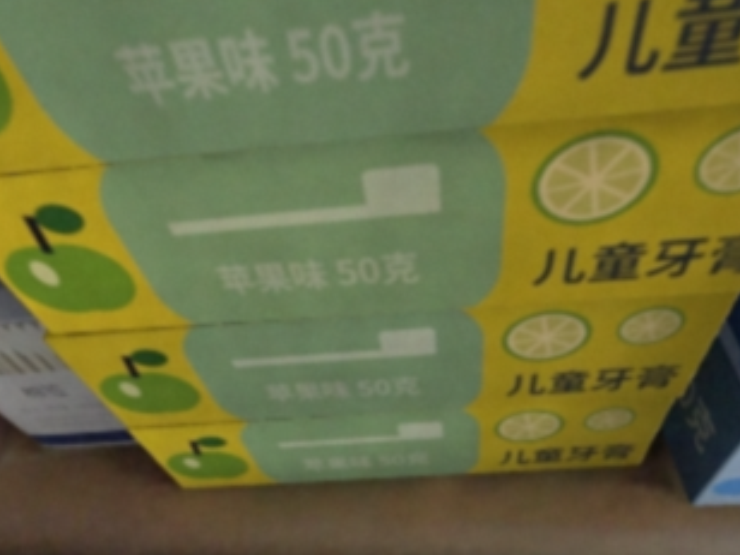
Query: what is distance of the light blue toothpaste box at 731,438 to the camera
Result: 5.2 inches.
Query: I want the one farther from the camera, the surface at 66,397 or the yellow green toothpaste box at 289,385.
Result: The surface at 66,397.
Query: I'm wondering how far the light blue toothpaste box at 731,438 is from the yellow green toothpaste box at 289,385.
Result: 4.2 inches.
